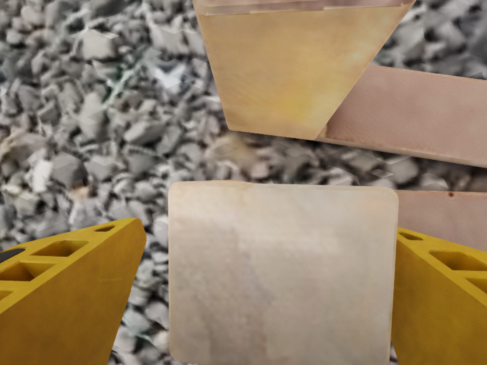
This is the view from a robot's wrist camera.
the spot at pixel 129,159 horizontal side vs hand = left
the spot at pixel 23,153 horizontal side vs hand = left
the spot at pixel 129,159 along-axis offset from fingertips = 3.5 in
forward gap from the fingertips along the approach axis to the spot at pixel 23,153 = 4.0 in
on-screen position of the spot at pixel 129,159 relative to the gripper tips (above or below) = above
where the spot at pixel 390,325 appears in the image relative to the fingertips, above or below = below
